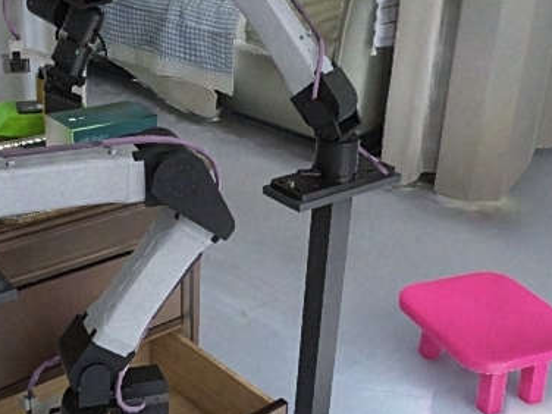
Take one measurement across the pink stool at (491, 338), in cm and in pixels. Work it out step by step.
Actual size ≈ 30.8 cm
Edge pixels: (420, 282), (546, 381)
Apparent size = √((546 - 420)² + (381 - 282)²) = 160 px
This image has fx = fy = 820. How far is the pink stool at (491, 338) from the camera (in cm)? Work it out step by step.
Depth = focal length · actual size / apparent size = 820 · 30.8 / 160 = 157.8 cm
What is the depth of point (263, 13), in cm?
114.3
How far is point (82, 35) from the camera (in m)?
1.313
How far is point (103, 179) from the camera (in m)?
0.854
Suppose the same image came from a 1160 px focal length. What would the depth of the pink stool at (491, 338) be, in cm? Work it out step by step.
Depth = focal length · actual size / apparent size = 1160 · 30.8 / 160 = 223.3 cm
